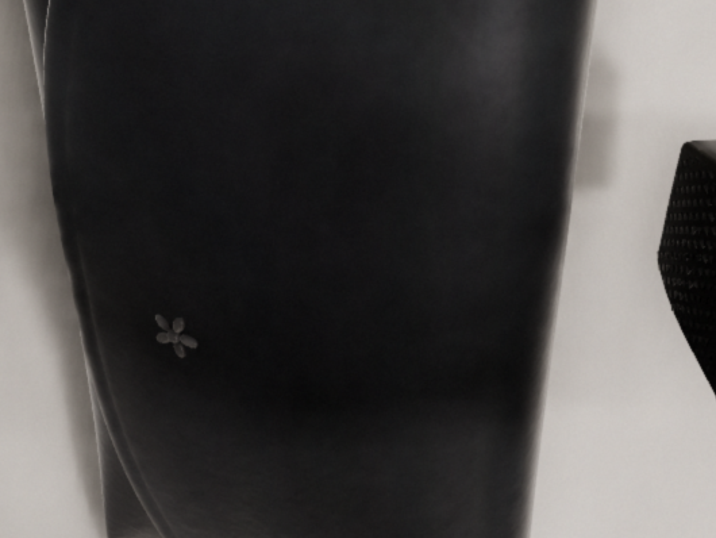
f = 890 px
how far to strafe and how far to raise or lower to aim at the spot at column 581, row 503
Shift 5.2 centimeters right and 7.7 centimeters down.
Determine the axial distance between the fingertips and the spot at column 581, row 503.
That'd be 0.9 centimeters.
